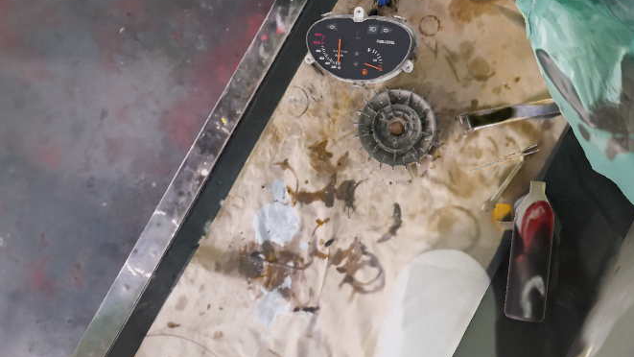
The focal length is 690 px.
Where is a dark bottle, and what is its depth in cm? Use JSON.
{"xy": [525, 245], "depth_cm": 109.4}
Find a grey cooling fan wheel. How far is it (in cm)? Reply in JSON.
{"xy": [403, 121], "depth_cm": 113.9}
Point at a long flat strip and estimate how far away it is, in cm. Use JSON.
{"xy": [505, 113], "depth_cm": 116.9}
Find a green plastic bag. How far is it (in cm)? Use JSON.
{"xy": [606, 72], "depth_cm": 98.7}
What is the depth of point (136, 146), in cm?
198.3
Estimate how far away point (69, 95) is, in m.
1.998
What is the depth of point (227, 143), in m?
1.181
